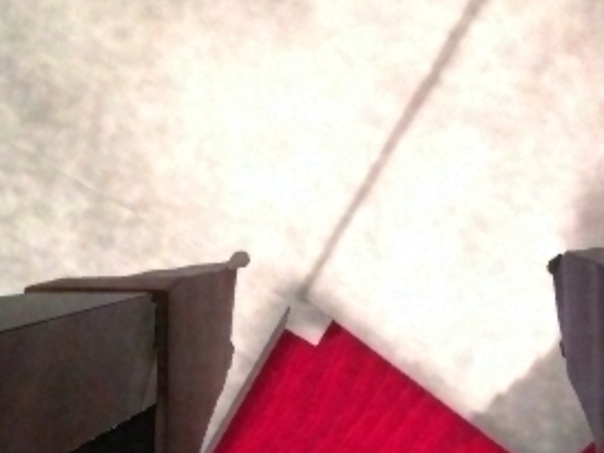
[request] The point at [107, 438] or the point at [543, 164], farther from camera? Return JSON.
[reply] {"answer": "point at [543, 164]"}
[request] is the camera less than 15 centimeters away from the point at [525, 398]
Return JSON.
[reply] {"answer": false}
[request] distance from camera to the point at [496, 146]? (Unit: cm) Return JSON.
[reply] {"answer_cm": 19.9}
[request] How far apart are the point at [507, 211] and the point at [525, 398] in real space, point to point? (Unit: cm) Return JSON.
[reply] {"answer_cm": 3.0}
